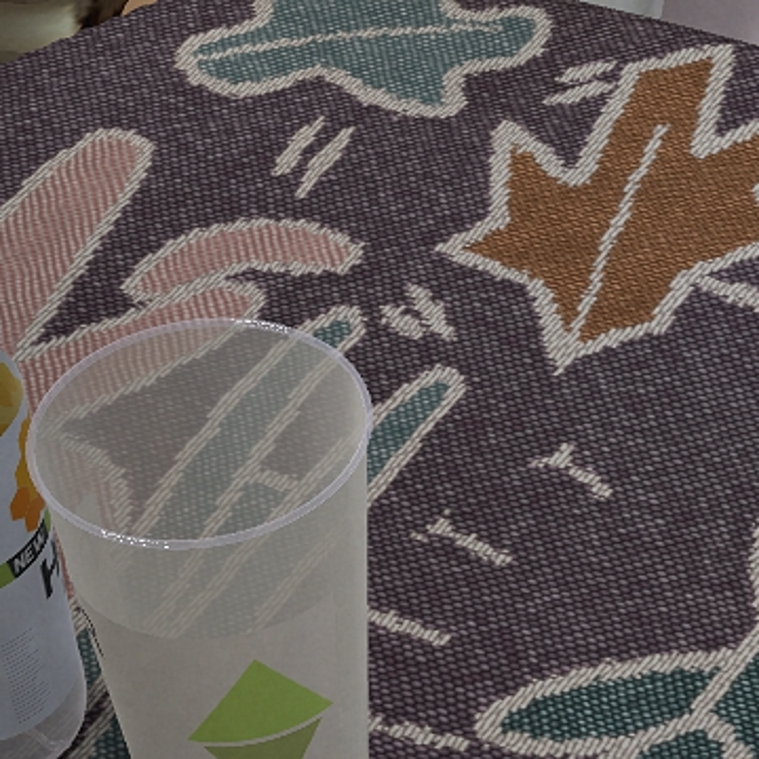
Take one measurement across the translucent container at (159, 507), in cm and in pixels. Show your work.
Physical size ≈ 7.6 cm
Edges: (59, 538), (366, 538)
Size in pixels = 366 - 59 = 307 px
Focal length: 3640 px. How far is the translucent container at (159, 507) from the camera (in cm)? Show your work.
Distance = focal length * physical size / size in pixels = 3640 * 7.6 / 307 = 90.1 cm
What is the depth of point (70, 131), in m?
1.25
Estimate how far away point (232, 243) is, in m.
1.20
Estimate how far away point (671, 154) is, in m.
1.23
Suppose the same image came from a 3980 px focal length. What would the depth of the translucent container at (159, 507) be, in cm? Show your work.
Distance = focal length * physical size / size in pixels = 3980 * 7.6 / 307 = 98.5 cm
